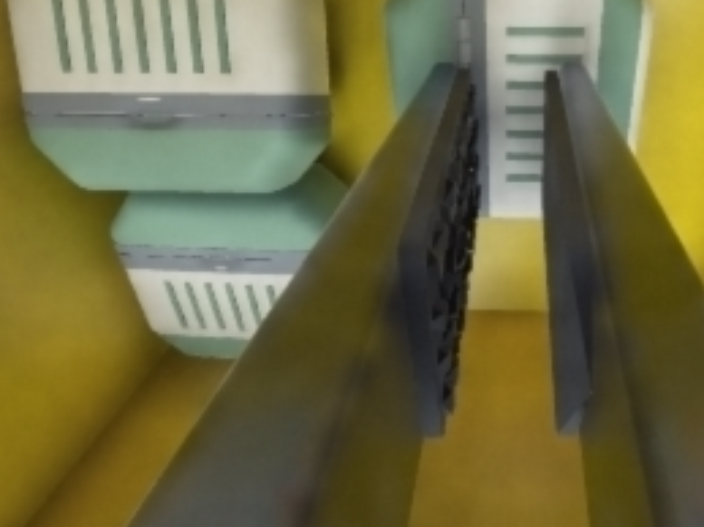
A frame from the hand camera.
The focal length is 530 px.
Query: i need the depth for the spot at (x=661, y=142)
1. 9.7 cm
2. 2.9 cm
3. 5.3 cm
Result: 1.
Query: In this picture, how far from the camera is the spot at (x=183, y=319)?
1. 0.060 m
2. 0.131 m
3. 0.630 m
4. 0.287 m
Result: 2.
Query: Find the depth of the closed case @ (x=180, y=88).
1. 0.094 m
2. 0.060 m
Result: 1.
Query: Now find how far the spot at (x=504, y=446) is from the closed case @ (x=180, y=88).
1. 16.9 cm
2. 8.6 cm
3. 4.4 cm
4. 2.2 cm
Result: 2.
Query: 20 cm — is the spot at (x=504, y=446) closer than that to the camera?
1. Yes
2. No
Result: 1.
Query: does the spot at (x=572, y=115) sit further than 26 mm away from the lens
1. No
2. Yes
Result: 2.
